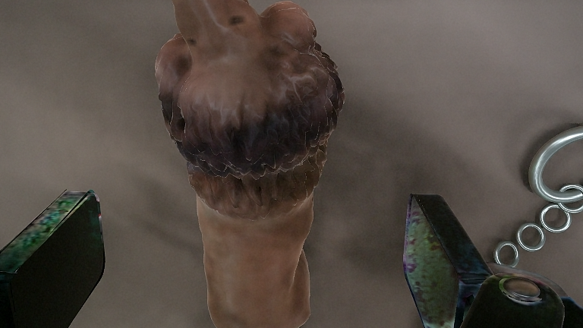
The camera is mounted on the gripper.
- my fingertips and the keychain near (x=545, y=154): how far apart in cm?
- 8.7 cm.
- How far is the point at (x=561, y=111) from where the fingertips are in cm?
- 9.8 cm.
- what correction lines the end effector up with the point at (x=351, y=91)? horizontal and vertical
Give it in cm.
- Right by 2.6 cm and up by 2.6 cm.
- What's the sideways correction so the jaws line up with the point at (x=182, y=175) in cm?
- Left by 2.8 cm.
